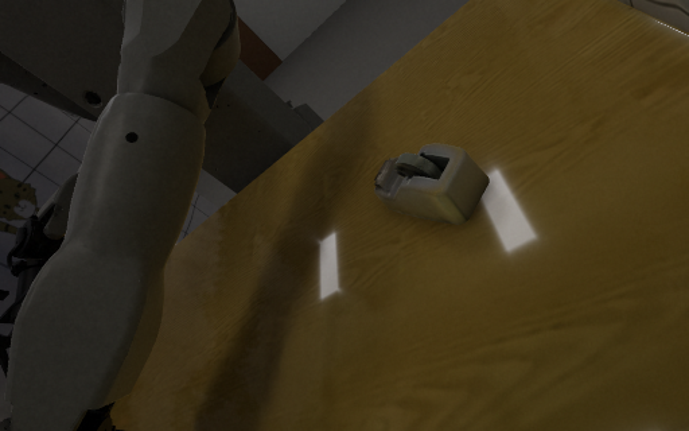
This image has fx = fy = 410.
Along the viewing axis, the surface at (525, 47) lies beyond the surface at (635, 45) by 10.2 centimetres.
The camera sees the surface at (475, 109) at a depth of 45.3 centimetres.
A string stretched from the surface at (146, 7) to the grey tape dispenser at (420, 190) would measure 32.4 centimetres.
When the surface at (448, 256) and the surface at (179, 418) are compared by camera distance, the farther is the surface at (179, 418).
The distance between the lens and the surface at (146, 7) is 40.3 centimetres.
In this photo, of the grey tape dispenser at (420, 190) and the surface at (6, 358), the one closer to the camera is the grey tape dispenser at (420, 190).
